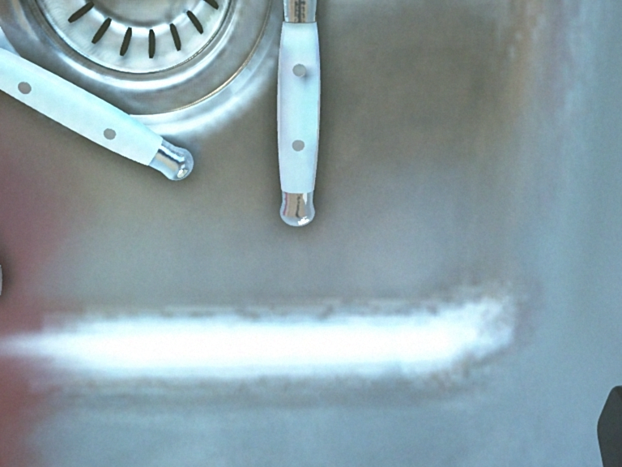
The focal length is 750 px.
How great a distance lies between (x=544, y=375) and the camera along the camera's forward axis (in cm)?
30.2

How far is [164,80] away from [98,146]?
0.039 m

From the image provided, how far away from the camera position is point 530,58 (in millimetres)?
285

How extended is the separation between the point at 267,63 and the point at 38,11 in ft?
0.309

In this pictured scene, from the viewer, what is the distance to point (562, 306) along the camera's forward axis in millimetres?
302

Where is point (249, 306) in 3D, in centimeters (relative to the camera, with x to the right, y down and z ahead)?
(-2.8, 3.3, 34.0)

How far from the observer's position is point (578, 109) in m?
0.275

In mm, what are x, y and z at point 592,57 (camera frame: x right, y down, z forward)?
(100, -62, 264)

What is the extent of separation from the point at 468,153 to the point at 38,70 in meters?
0.174

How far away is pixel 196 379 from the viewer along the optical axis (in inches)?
13.18

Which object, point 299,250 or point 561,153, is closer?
point 561,153

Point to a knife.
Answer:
[297, 197]

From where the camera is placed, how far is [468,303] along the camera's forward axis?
0.335 meters

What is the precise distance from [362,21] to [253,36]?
1.73 inches

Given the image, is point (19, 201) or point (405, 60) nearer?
point (405, 60)

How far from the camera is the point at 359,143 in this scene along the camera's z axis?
1.025 ft

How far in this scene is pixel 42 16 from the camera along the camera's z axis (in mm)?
301
